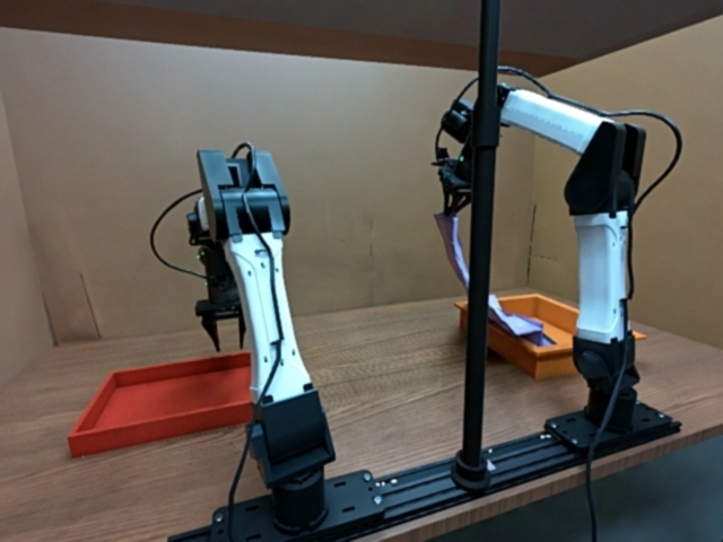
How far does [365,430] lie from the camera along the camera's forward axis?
632mm

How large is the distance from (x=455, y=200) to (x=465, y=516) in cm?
56.5

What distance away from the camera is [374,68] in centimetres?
113.5

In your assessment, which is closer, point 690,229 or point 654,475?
point 690,229

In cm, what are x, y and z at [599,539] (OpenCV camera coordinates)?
(78.5, 88.6, 121.2)

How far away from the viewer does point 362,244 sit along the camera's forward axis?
1218 millimetres

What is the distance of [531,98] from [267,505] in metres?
0.716

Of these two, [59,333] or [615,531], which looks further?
[615,531]

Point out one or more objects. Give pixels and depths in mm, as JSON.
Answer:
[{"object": "red container", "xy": [160, 414], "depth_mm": 678}]

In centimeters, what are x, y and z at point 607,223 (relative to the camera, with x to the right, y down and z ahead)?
(35.4, -6.9, 52.9)

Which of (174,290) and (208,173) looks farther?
(174,290)

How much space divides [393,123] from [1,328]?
1.142 metres

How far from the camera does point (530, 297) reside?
111.6 cm

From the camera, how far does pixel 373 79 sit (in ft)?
3.741

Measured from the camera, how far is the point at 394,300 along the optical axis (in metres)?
1.290

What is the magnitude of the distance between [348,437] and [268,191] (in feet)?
1.379

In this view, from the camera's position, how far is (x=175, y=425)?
618 mm

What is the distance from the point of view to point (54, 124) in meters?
0.907
